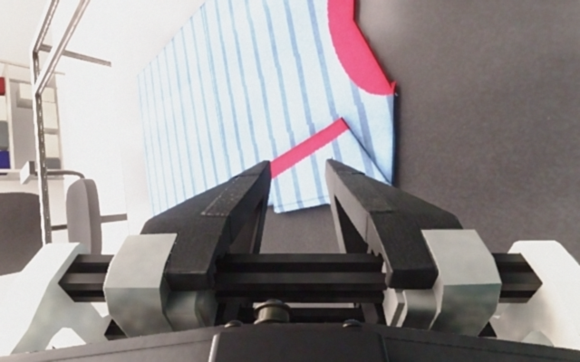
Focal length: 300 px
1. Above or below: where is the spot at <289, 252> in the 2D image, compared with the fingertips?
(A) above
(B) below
(B)
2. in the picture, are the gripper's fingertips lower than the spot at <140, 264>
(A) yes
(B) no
(B)
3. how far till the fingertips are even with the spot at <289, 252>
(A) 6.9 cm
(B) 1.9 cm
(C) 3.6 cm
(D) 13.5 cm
(A)
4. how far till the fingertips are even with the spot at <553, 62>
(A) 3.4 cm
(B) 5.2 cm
(B)
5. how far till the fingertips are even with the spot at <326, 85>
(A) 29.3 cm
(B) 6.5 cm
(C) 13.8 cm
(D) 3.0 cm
(C)
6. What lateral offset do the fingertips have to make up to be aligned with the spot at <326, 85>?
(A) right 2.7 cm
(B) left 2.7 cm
(A)
